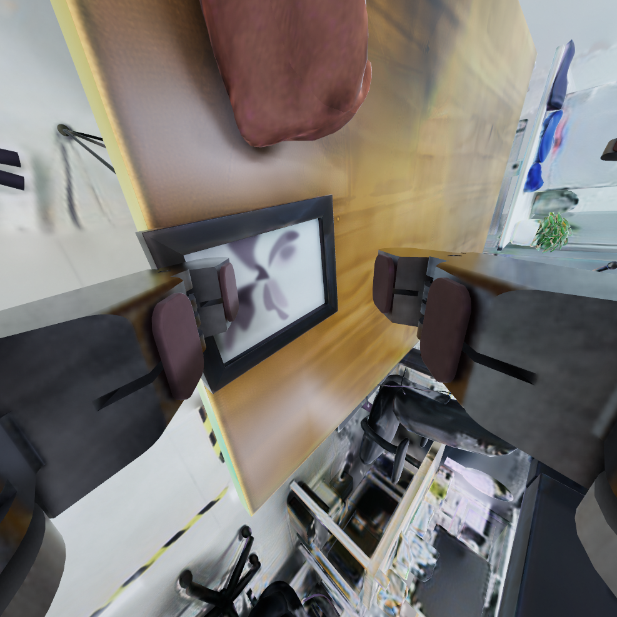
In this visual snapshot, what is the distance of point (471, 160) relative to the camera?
0.526 metres

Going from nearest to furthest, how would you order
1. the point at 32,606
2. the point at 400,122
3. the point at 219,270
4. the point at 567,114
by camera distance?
1. the point at 32,606
2. the point at 219,270
3. the point at 400,122
4. the point at 567,114

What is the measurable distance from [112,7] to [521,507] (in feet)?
2.502

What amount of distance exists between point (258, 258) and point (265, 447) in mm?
209

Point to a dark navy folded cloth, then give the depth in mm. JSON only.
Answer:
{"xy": [561, 80], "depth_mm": 882}

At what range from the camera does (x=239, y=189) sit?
0.547 ft

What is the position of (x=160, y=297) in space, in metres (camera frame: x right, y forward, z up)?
(-0.040, 0.060, 0.002)

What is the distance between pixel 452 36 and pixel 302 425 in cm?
53.3

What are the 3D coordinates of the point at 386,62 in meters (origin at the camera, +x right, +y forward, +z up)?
(0.072, 0.254, 0.233)

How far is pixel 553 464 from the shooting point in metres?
0.049

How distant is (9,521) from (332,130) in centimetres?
19.5

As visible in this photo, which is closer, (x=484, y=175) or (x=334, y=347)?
(x=334, y=347)

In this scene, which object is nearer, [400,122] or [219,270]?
[219,270]

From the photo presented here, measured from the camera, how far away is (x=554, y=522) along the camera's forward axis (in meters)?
0.352

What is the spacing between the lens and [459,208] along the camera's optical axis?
0.550 meters

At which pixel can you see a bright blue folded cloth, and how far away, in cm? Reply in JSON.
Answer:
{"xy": [551, 122], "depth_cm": 96.1}

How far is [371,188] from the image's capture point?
28.6 cm

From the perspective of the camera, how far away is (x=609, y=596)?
28.6cm

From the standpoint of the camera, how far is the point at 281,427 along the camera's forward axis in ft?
0.861
